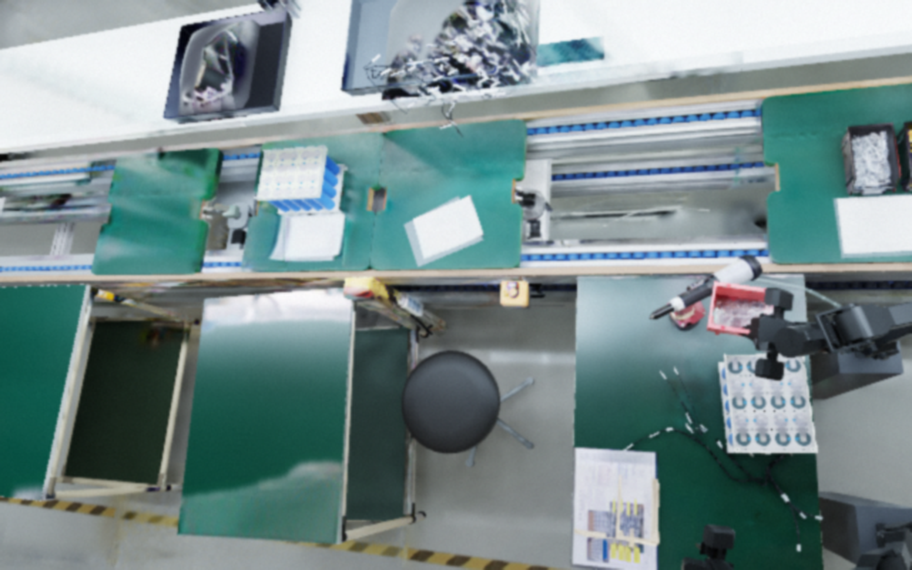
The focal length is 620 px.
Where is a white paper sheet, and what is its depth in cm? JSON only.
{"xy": [422, 232], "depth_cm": 198.6}
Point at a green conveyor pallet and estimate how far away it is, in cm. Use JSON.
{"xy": [800, 161], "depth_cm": 169.5}
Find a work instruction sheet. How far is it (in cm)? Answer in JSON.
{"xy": [604, 557], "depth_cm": 162.4}
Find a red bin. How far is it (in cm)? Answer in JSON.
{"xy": [737, 291], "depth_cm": 136.8}
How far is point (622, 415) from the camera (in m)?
1.704
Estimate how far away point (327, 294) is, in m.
2.083
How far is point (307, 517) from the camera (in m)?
1.900
